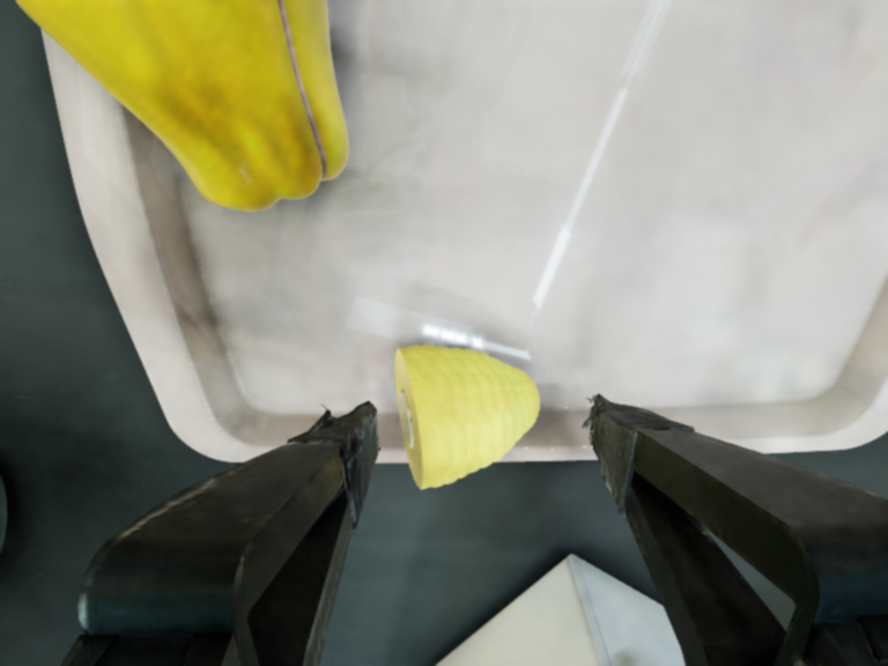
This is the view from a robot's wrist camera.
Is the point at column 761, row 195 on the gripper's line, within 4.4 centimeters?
Nope
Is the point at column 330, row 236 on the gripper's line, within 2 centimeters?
Nope
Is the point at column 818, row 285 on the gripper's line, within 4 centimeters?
Nope
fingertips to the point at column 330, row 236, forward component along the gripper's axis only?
1.8 centimeters
